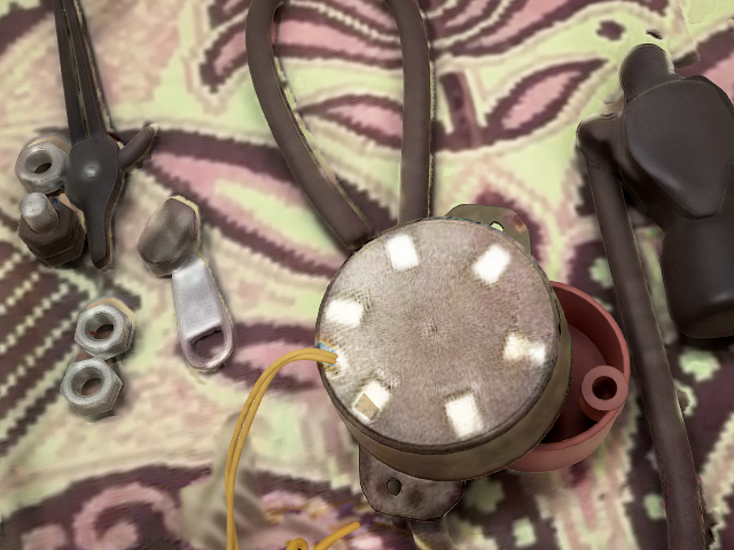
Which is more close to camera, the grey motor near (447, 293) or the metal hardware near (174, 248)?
the grey motor

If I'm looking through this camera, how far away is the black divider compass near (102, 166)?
I'd say 0.258m.

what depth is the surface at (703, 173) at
Around 0.228m.

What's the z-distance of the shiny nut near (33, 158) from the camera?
About 0.261m.

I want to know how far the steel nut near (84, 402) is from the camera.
Around 0.225m.

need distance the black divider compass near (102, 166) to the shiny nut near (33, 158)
~0.020m

